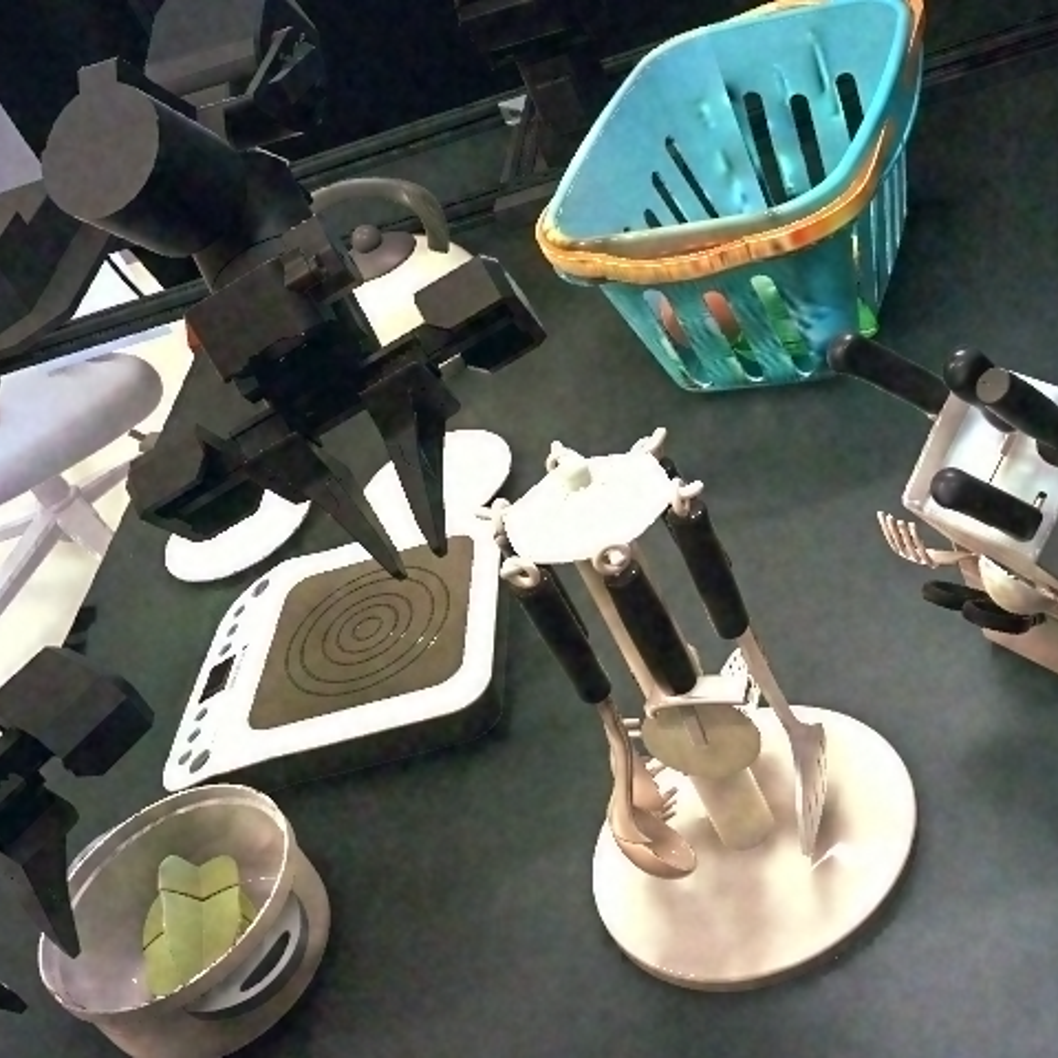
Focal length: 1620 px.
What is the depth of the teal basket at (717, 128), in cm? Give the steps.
Actual span ≈ 24.0 cm
Edge pixels: (700, 392), (745, 13)
Apparent span = √((745 - 700)² + (392 - 13)²) = 382 px
Depth = focal length · actual span / apparent span = 1620 · 24.0 / 382 = 101.8 cm
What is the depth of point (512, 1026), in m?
0.647
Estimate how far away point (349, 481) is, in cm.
71.3
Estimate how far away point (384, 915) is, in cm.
71.5
